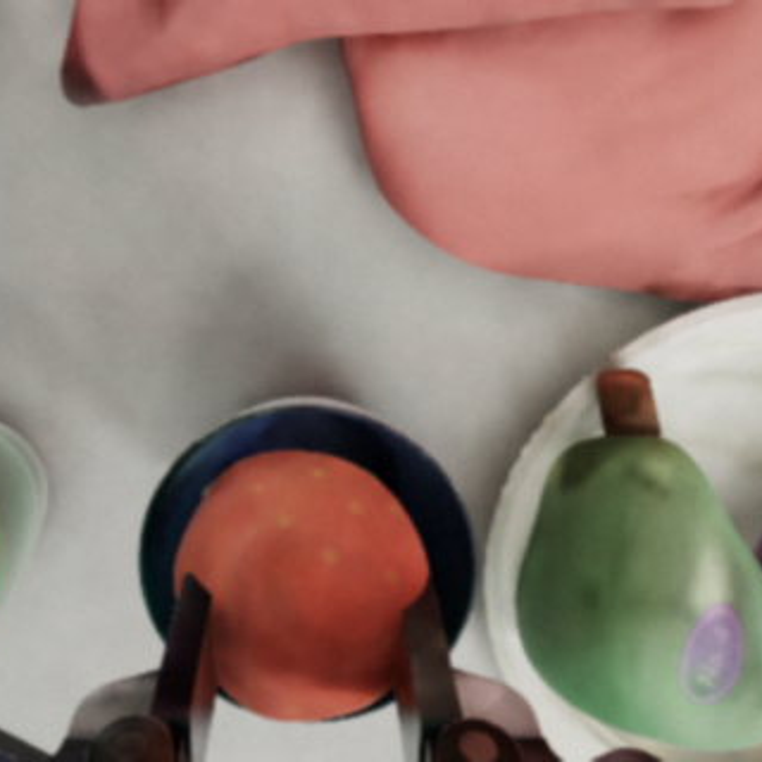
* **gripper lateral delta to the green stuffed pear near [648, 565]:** right 0.08 meters
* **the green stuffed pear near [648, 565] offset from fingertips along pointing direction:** 0.03 meters
